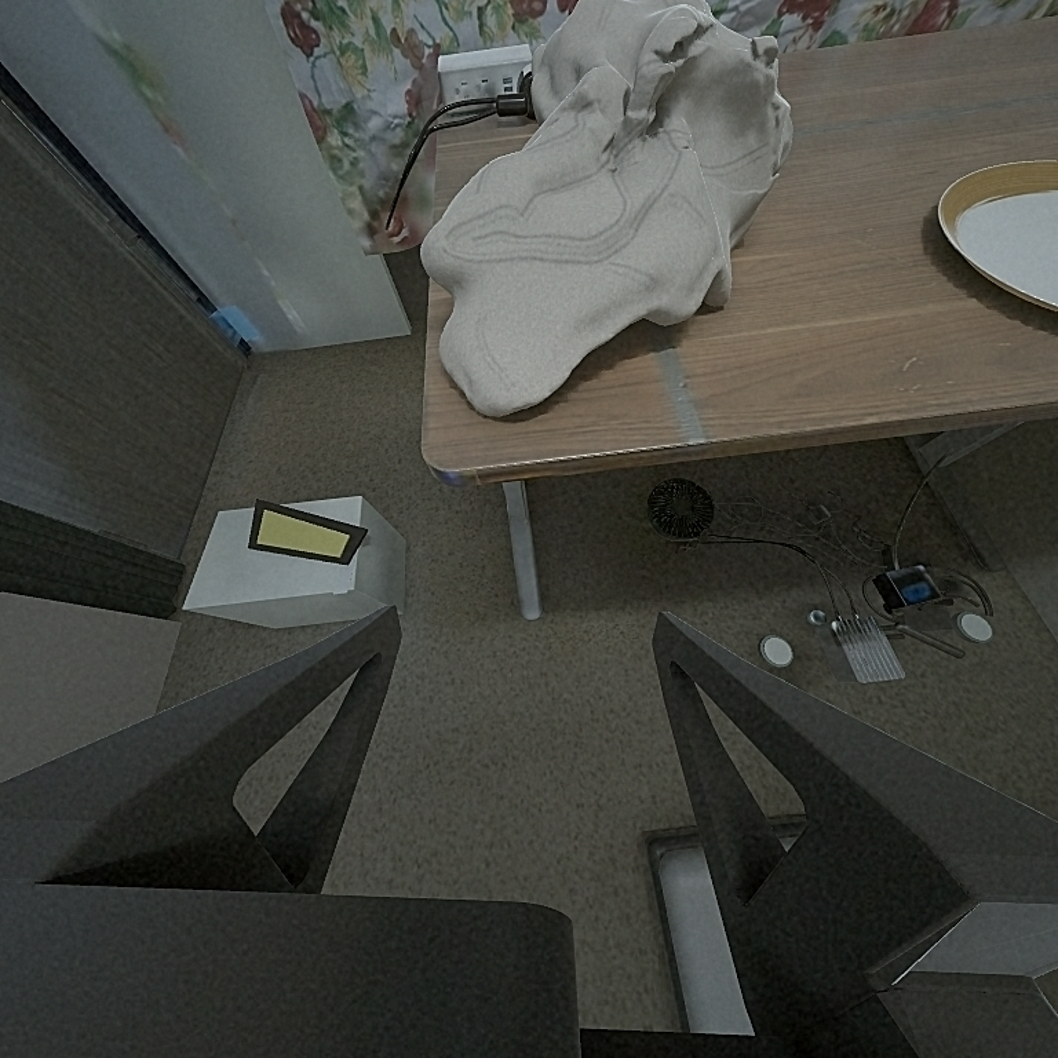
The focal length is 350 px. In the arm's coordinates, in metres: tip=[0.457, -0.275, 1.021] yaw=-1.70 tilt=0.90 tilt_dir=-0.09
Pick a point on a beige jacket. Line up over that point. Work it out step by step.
Beige jacket: pixel (539, 245)
Going straight down, the gripper lands at: (550, 678)
Gap right in the image ≈ 0.001 m
Gap up in the image ≈ 0.278 m
Image right, in the arm's axes = (cos(yaw), sin(yaw)) = (cos(-1.70), sin(-1.70)) = (-0.129, -0.992)
Image up, in the arm's axes = (-sin(yaw), cos(yaw)) = (0.992, -0.129)
Move = gap right × image right + gap up × image up = 0.001 × (-0.129, -0.992) + 0.278 × (0.992, -0.129) = (0.276, -0.037) m
Target = tip + move = (0.457, -0.275) + (0.276, -0.037) = (0.733, -0.312) m
Distance to move = √(0.276² + (-0.037)²) = 0.278 m
Already lined up (within 0.02 m)? 0.278 ≥ 0.02, so no
